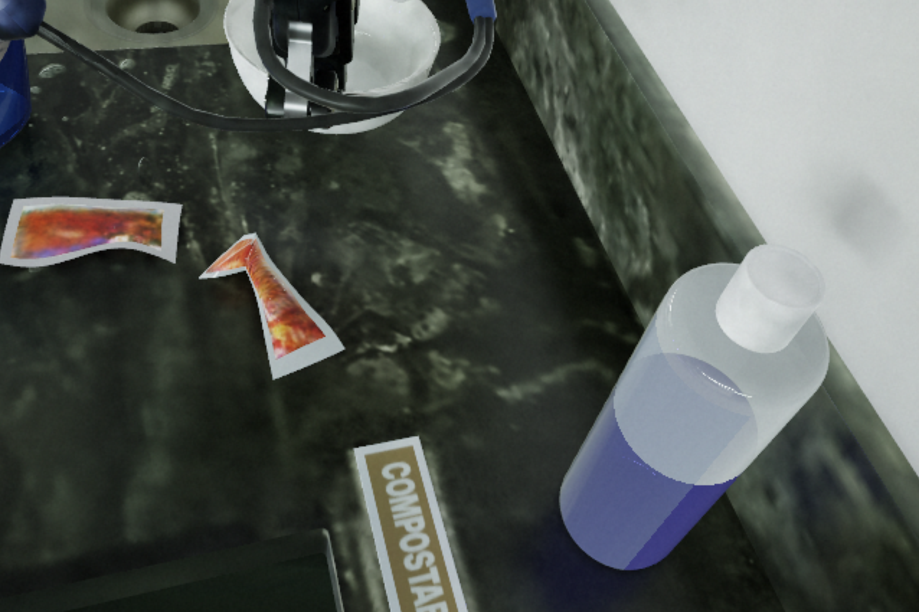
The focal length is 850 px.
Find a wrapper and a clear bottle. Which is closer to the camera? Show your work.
Wrapper: at (101, 225), depth ≈ 44.7 cm
Clear bottle: at (664, 405), depth ≈ 28.5 cm
Depths: 28.5 < 44.7
Closer to the camera: clear bottle
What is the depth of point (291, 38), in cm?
33.4
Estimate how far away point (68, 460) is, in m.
0.370
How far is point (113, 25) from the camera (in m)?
0.795
